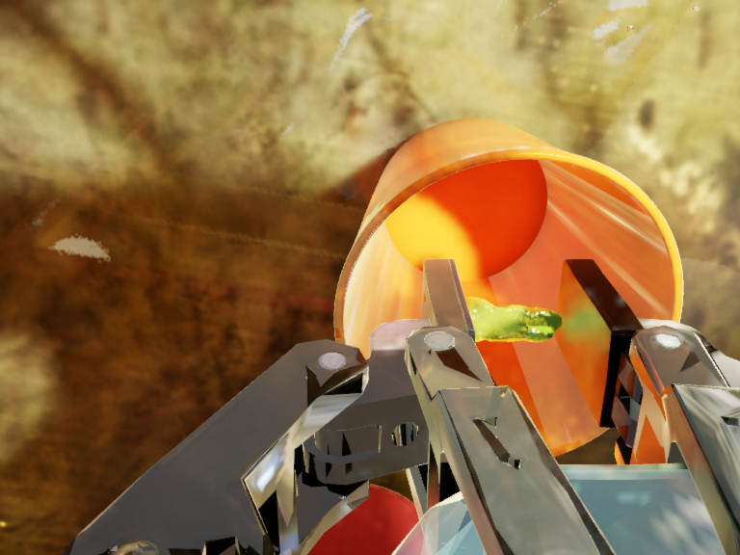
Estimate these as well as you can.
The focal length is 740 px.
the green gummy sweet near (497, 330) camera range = 17.0 cm.
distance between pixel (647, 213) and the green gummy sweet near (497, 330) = 4.1 cm.
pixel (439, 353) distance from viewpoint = 12.3 cm.
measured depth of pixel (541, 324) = 16.8 cm.
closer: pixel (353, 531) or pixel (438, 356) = Pixel (438, 356).
